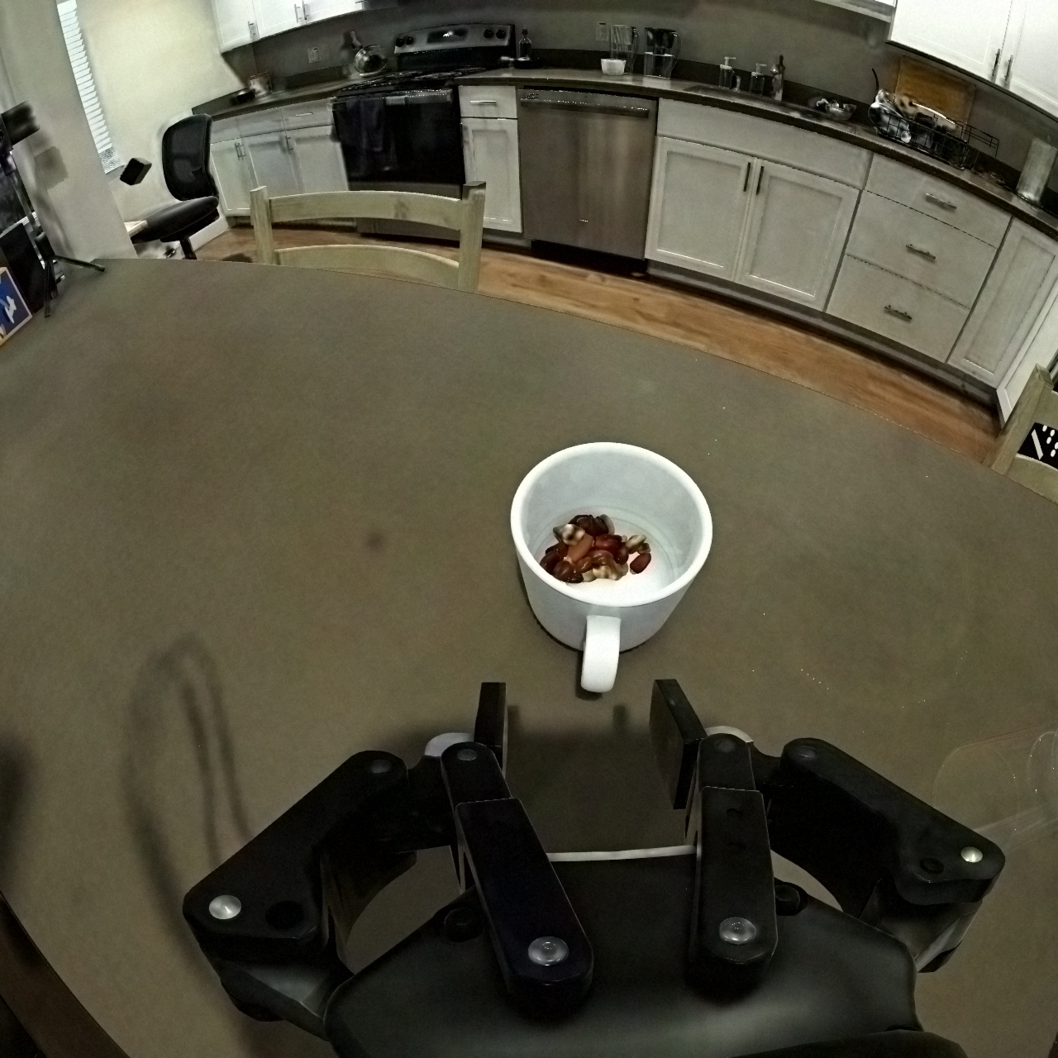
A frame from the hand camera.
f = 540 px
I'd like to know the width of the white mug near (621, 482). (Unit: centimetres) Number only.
8.9

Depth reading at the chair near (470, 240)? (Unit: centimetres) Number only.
62.3

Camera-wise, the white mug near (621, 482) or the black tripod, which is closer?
white mug

